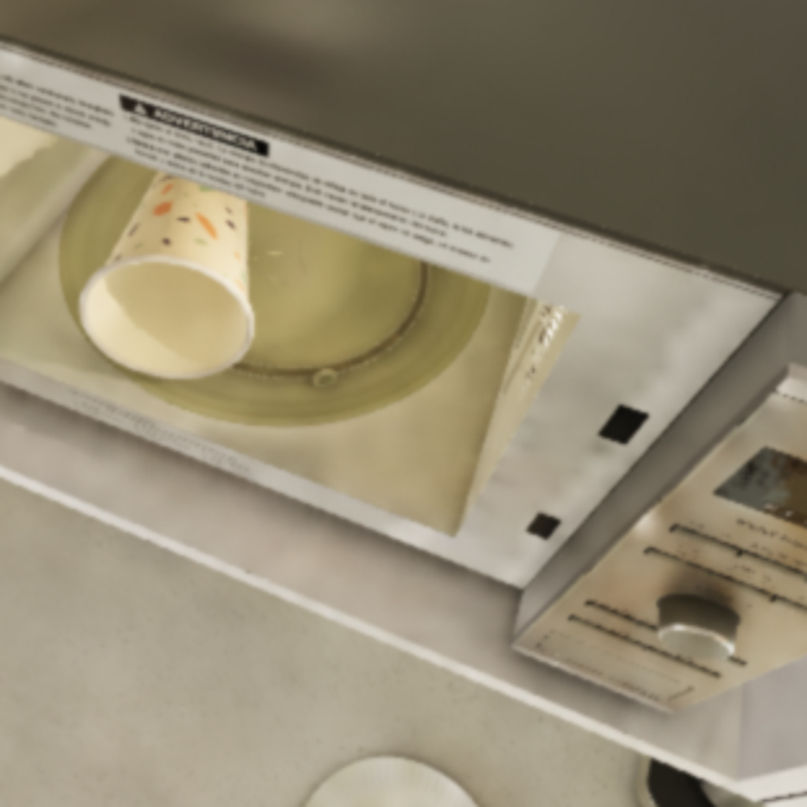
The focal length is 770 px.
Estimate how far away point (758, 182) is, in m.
0.24
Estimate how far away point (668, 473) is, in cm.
25.9
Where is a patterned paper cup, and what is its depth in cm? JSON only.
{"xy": [198, 291], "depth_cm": 47.3}
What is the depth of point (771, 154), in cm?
24.9
